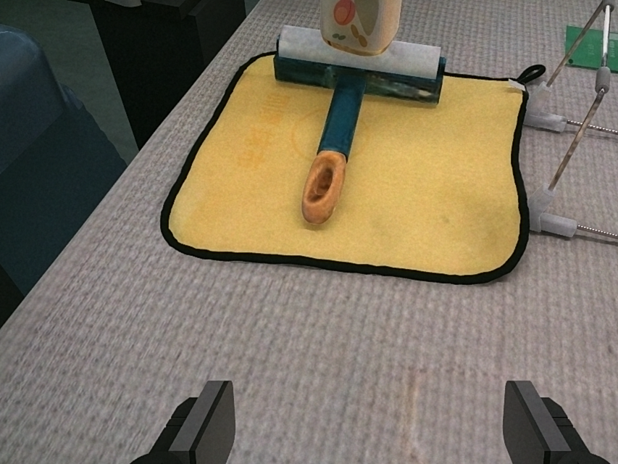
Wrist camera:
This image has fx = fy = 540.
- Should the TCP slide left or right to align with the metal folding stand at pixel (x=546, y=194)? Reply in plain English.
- In this image, the metal folding stand at pixel (x=546, y=194) sits on the gripper's right.
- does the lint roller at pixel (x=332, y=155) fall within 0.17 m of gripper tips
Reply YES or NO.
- NO.
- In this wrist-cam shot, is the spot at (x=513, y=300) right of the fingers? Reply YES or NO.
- YES.
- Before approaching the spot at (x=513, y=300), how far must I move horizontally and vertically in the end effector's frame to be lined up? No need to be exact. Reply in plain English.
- In the gripper frame, pointing the fingers straight at the spot at (x=513, y=300) calls for a shift of 4 in right and 2 in down.
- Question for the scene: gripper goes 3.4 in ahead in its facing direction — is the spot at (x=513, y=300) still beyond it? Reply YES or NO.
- YES.
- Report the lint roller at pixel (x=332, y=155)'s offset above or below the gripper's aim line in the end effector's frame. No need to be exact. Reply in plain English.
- The gripper's vertical error to the lint roller at pixel (x=332, y=155), expressed in its own frame, is 2 in up.
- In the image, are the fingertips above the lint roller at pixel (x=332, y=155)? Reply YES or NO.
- NO.
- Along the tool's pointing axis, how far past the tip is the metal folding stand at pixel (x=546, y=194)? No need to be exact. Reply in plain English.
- Looking down the gripper's axis, the fingertips are behind the metal folding stand at pixel (x=546, y=194) by 9 in.
